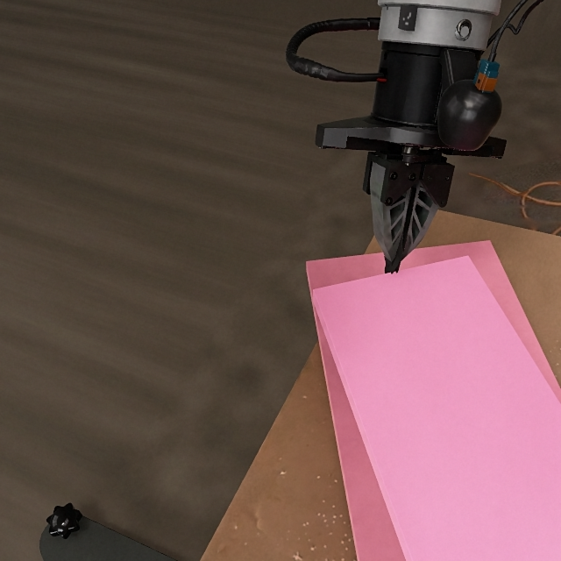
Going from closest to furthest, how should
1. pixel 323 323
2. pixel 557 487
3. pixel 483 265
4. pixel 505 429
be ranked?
pixel 557 487
pixel 505 429
pixel 323 323
pixel 483 265

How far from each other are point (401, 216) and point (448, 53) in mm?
121

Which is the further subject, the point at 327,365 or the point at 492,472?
the point at 327,365

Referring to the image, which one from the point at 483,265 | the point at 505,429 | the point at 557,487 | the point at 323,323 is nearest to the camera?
the point at 557,487

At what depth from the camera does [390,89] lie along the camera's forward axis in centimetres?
42.4

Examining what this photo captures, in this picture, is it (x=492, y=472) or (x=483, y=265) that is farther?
(x=483, y=265)

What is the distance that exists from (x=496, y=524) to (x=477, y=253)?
1.182 feet

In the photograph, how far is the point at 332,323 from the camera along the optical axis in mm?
458

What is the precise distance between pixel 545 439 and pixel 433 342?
96 mm

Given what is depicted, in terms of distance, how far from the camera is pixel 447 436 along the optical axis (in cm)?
39.3

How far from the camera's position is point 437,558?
0.344m

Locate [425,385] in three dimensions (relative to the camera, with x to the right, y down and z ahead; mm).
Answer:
(98, 71, 419)

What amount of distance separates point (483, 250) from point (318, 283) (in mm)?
183

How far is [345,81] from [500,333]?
209 millimetres

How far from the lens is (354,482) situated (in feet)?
1.637

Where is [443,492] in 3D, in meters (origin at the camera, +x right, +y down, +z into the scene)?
(0.098, 0.127, 0.369)

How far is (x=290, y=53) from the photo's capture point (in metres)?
0.437

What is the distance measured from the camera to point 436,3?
387 millimetres

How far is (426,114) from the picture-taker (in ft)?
1.368

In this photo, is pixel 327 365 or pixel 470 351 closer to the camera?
pixel 470 351

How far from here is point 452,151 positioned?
1.499ft

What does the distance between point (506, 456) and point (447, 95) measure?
22.7 cm

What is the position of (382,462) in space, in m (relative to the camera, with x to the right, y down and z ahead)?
(0.064, 0.113, 0.384)
